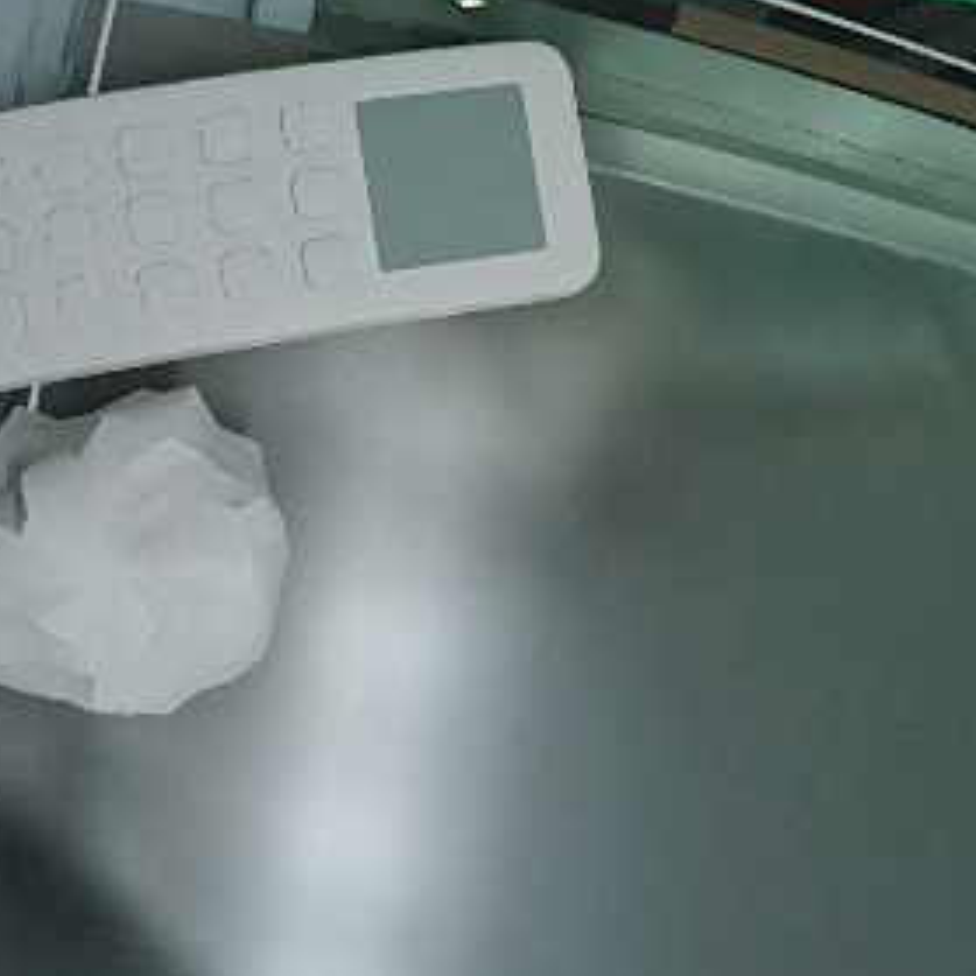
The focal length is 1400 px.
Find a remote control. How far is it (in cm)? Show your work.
Position in the image: (29, 288)
Opposite edges: (221, 73), (266, 342)
Span in pixels = √((266 − 221)² + (342 − 73)²) = 273 px
Real span ≈ 4.3 cm
Distance from the camera = focal length × real span / span in pixels = 1400 × 4.3 / 273 = 22.1 cm
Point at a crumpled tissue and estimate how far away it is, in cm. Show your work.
Position in the image: (113, 557)
Opposite edges: (85, 416), (127, 713)
Span in pixels = √((127 − 85)² + (713 − 416)²) = 300 px
Real span ≈ 4.7 cm
Distance from the camera = focal length × real span / span in pixels = 1400 × 4.7 / 300 = 21.9 cm
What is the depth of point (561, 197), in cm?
22.4
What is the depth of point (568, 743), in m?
0.25
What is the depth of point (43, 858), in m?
0.23
